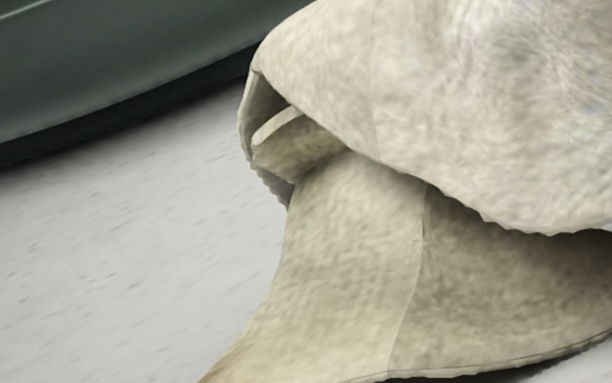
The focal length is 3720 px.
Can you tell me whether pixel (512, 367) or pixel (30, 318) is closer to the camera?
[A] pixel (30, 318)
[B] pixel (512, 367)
B

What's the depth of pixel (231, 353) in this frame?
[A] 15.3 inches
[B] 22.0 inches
B

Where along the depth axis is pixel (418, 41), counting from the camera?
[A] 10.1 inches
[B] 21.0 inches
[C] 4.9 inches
B

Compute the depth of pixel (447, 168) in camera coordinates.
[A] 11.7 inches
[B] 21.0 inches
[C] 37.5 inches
B

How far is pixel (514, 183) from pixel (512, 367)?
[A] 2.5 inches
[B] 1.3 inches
B

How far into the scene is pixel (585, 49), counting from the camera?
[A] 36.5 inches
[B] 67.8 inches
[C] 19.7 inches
C

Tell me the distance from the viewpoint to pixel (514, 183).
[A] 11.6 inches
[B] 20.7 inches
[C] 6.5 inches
B

